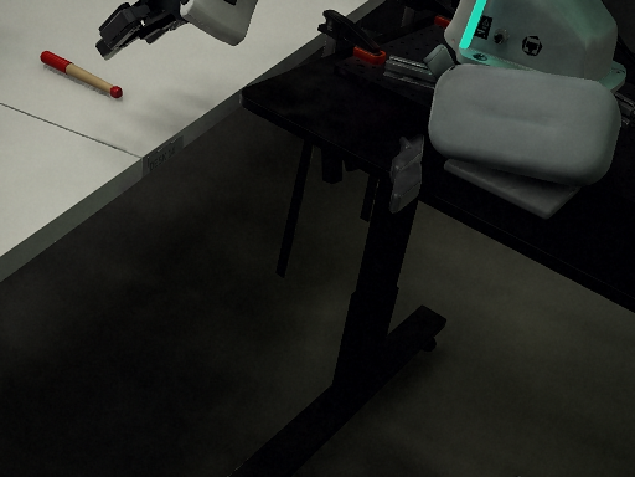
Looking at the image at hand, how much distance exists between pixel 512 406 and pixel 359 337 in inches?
18.73

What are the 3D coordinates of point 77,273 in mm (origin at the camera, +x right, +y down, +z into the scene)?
(-557, 82, 1734)

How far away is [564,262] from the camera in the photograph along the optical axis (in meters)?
0.683

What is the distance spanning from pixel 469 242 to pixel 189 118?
1.299 m

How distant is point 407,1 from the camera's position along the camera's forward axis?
1119mm

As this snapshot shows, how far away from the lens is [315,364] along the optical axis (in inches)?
63.11

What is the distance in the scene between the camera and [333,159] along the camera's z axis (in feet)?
3.423

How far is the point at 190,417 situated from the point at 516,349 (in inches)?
30.07

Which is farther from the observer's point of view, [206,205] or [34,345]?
[206,205]

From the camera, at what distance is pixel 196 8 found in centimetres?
67.3

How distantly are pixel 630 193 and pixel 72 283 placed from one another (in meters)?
1.292

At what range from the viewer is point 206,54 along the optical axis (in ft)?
3.395

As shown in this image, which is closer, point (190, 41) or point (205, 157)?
point (190, 41)

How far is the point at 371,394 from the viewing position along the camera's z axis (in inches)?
56.71

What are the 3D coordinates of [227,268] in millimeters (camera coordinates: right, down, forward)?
(-219, 74, 1819)

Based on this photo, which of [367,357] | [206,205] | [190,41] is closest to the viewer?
[190,41]

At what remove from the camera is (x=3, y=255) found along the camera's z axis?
0.648 meters
